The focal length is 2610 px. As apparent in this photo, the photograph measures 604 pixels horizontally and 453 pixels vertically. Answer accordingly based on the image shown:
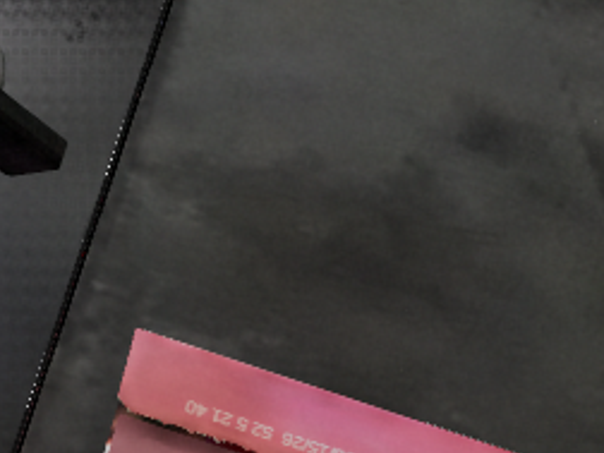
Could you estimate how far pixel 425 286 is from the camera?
0.936 meters

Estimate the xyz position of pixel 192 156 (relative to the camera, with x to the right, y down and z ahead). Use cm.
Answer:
(-3.9, -2.5, 94.3)

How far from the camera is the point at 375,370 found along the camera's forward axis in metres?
0.920

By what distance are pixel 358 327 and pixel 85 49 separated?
0.466ft

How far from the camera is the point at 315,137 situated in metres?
0.953

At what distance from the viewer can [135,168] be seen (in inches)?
36.91

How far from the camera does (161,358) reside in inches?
29.41

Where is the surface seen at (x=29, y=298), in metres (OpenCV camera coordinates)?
(-0.095, 0.025, 0.905)

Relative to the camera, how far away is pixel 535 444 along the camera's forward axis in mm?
918

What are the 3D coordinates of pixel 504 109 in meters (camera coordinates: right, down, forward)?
(0.074, -0.043, 0.970)

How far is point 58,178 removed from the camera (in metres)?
0.925

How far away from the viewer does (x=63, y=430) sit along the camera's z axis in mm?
893

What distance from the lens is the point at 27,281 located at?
90.7 centimetres
